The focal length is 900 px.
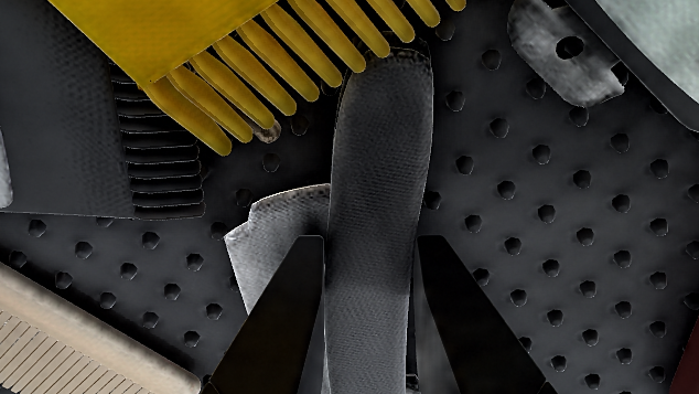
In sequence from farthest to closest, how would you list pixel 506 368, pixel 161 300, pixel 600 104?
pixel 161 300 → pixel 600 104 → pixel 506 368

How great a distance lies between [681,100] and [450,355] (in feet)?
0.151

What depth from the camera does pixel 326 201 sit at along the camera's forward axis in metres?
0.133

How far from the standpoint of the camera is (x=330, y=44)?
0.110 metres

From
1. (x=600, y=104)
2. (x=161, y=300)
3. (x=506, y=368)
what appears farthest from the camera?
(x=161, y=300)

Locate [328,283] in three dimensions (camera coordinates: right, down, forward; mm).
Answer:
(-3, 13, 140)

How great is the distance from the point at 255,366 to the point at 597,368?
0.079m

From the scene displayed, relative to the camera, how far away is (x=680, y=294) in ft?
0.501

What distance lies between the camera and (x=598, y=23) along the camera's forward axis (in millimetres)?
113

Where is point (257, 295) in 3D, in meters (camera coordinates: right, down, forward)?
(-0.015, 0.016, 0.145)

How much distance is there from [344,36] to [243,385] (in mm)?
44

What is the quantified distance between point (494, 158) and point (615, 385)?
0.187 ft

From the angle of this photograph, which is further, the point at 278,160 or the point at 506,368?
the point at 278,160

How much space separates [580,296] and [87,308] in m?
0.085

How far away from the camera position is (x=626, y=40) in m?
0.115

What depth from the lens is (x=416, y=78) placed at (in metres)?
0.118

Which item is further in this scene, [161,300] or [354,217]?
[161,300]

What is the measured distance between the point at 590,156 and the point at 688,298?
0.035 meters

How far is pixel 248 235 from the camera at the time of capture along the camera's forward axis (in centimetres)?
13.7

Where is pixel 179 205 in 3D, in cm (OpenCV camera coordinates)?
(-2.5, 0.1, 13.4)

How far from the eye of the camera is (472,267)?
150 millimetres

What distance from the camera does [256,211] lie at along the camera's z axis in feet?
0.442

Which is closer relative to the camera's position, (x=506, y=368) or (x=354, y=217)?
(x=506, y=368)
